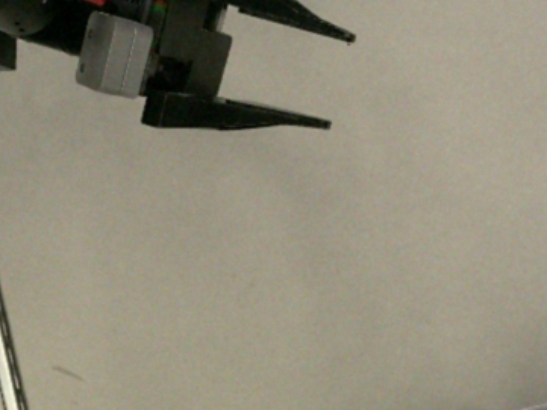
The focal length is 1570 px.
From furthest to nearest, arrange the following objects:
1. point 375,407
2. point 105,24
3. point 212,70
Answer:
point 375,407, point 212,70, point 105,24

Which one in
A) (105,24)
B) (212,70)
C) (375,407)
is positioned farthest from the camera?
(375,407)

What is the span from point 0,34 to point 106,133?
21.8 centimetres

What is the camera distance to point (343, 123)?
1.20 m

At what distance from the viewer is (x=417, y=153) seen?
1197mm

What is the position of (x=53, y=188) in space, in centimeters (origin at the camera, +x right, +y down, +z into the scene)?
(-16.9, -1.3, 121.0)

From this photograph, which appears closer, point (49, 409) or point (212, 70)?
point (212, 70)

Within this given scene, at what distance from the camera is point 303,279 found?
3.915ft

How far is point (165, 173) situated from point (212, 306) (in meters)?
0.11

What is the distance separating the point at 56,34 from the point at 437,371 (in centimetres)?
40.3

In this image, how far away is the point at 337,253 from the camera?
119.4 centimetres

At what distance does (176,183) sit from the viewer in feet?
3.95

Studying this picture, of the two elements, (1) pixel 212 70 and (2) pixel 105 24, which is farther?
(1) pixel 212 70

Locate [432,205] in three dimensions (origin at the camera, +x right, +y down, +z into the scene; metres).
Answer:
(0.120, 0.000, 1.193)

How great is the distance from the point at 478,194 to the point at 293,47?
180 millimetres

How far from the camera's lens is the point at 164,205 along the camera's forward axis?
120.4 cm

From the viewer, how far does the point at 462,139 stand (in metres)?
1.20

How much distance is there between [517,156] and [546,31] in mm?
99

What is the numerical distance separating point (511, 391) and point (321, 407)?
0.14 meters

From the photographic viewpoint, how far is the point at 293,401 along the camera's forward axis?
3.891 feet

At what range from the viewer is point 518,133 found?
1.19m

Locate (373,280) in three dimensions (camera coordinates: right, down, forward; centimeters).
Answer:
(7.6, 5.7, 119.0)
